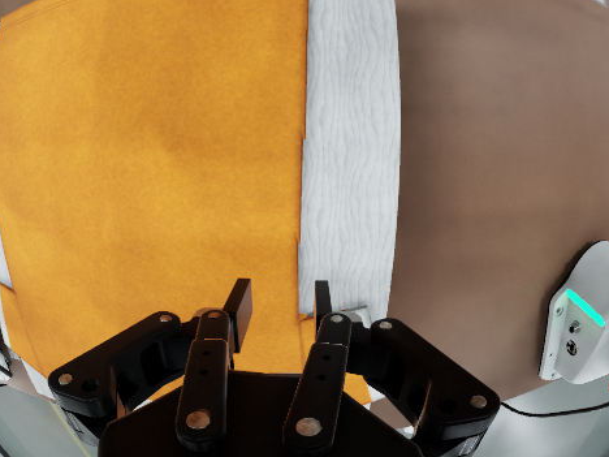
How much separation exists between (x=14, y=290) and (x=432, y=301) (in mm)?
455

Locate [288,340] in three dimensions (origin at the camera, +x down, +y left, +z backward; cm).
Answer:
(8.2, 1.1, -21.9)

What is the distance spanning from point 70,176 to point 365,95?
0.719 ft

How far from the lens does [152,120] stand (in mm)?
177

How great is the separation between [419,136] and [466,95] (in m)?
0.070

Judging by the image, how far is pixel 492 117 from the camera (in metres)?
0.270

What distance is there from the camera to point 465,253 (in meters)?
0.309

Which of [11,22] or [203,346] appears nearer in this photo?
[203,346]

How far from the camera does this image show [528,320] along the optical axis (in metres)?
0.335

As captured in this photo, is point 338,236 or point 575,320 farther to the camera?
point 575,320

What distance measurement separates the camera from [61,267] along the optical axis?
207mm

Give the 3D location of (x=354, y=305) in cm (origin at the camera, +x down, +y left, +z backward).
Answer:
(5.5, -3.6, -21.5)

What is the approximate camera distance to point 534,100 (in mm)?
262

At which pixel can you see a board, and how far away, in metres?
(361, 172), 0.191 metres

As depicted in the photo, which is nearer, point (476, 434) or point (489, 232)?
point (476, 434)

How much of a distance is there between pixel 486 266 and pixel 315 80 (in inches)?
10.94

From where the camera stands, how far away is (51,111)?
0.172 metres

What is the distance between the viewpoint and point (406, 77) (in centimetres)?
26.2
